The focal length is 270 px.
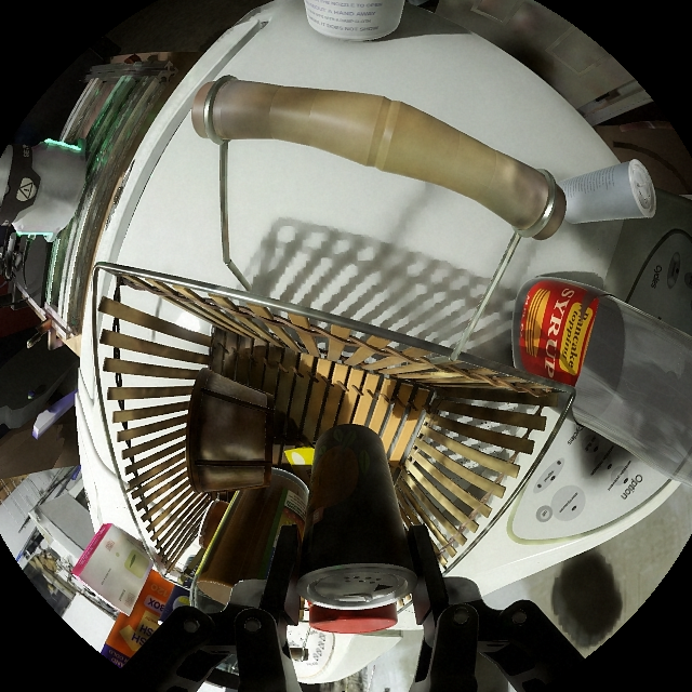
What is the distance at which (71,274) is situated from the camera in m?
0.278

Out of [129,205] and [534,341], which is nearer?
[534,341]

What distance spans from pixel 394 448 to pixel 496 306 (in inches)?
5.81

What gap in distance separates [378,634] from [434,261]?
1.693 feet

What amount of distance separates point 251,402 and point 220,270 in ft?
0.335

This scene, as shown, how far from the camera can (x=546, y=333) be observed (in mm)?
142

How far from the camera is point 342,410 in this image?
0.207 m

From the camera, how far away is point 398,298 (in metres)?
0.190

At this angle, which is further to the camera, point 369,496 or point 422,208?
point 422,208

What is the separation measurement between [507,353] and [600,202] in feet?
0.486

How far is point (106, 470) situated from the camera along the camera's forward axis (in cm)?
25.7

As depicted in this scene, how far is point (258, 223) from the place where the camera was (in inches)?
6.92

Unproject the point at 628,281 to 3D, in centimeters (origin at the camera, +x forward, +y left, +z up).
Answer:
(15.5, -27.6, 6.3)

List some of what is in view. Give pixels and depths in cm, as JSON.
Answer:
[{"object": "grey cylindrical container", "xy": [609, 200], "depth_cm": 10.5}, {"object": "black small can", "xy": [348, 507], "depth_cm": 8.6}, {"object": "basket", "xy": [215, 106], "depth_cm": 4.5}, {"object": "dark brown container", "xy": [213, 447], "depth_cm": 13.5}]

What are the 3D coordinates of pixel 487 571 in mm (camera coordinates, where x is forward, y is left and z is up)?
(180, -142, -227)

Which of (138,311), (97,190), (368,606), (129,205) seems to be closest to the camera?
(368,606)

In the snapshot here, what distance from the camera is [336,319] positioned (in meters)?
0.094

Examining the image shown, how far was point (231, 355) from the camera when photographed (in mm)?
197
